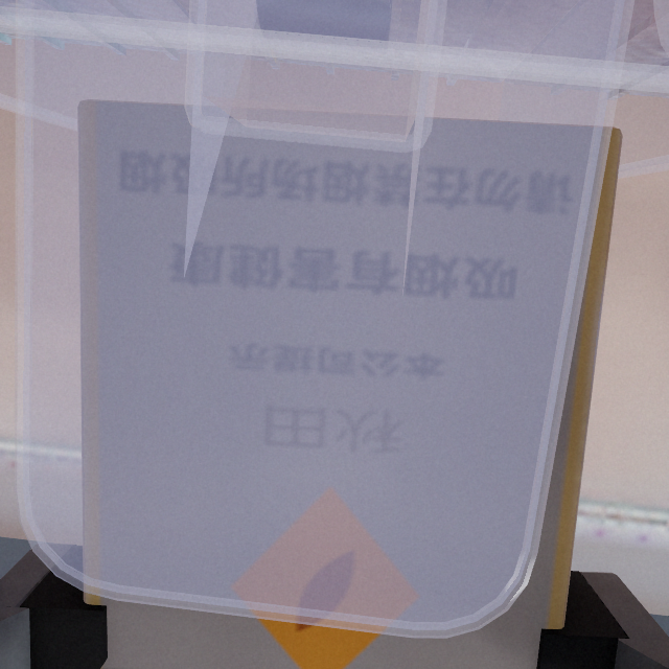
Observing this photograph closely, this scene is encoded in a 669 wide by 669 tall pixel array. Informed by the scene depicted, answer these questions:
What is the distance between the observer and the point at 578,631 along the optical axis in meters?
0.070

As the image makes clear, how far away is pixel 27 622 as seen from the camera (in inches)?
2.72

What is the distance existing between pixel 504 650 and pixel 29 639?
2.11 inches

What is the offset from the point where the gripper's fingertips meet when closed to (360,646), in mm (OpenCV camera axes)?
(4, -2, -18)

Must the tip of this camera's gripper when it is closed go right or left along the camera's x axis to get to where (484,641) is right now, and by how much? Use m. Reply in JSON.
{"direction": "right", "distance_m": 0.019}

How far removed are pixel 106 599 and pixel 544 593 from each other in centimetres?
4.9

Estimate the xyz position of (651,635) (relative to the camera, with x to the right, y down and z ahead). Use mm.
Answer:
(36, 34, 70)

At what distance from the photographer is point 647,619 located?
0.073 metres

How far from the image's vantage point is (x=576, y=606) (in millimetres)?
75

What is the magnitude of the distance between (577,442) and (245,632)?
0.141 feet

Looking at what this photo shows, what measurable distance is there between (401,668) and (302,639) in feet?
0.039

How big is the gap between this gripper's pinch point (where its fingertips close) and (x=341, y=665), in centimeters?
1.8

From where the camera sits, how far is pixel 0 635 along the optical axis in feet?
0.218

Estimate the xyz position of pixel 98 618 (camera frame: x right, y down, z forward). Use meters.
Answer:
(-0.026, 0.032, 0.070)

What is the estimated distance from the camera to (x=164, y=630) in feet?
0.233

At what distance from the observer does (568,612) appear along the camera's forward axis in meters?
0.074

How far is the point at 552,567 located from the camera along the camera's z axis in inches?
2.74

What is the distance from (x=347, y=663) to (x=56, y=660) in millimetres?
33

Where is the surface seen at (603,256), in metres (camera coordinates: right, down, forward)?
(0.028, -0.008, 0.064)

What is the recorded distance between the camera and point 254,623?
0.071 metres

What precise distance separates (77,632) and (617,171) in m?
0.077
